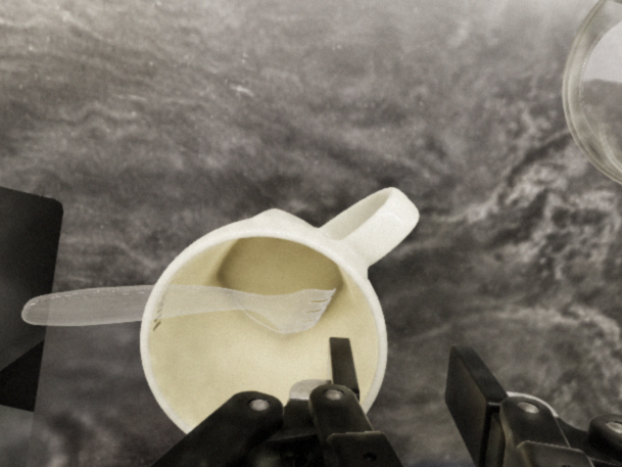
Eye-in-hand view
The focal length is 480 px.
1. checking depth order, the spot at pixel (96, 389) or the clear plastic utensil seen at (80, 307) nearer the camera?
The clear plastic utensil seen at (80, 307)
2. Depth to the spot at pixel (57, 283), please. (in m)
Roughly 0.29m
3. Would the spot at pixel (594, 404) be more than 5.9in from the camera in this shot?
Yes
